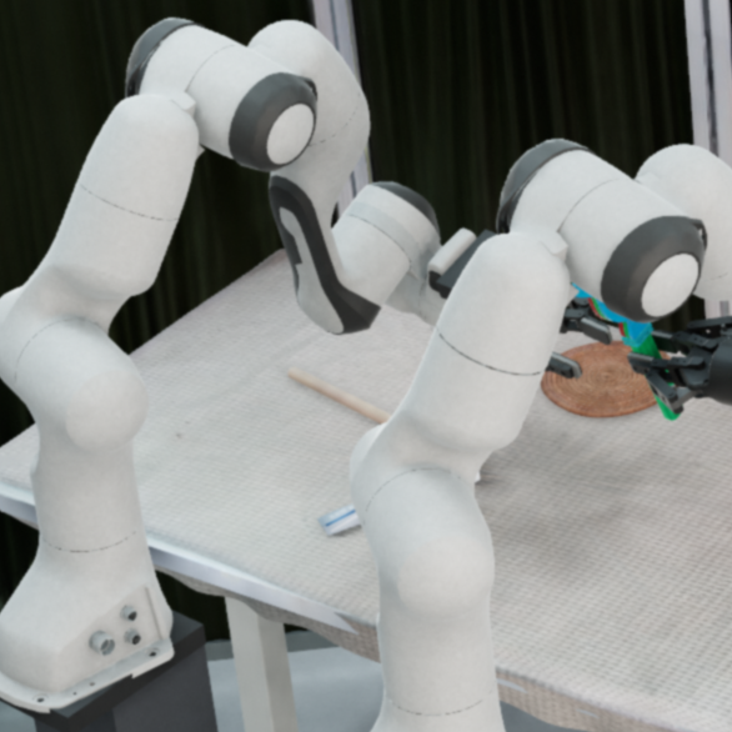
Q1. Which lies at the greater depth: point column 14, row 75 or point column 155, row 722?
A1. Point column 14, row 75

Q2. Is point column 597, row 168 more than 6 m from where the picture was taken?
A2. No

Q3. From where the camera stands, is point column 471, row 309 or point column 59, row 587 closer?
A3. Point column 471, row 309

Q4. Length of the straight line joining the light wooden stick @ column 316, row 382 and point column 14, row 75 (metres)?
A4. 0.63 m

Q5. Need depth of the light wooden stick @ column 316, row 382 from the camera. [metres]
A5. 4.38 m

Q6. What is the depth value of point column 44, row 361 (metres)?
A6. 3.74 m

